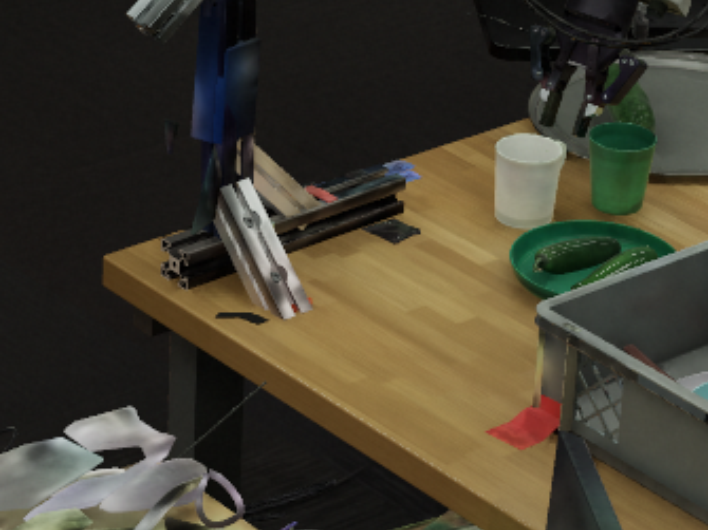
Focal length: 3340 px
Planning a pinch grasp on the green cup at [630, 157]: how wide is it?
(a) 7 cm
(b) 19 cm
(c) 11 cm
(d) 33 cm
a
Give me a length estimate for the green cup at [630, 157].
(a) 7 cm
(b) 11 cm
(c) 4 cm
b
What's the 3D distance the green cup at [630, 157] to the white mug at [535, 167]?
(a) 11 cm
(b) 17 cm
a
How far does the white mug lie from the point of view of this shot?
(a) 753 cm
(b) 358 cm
b
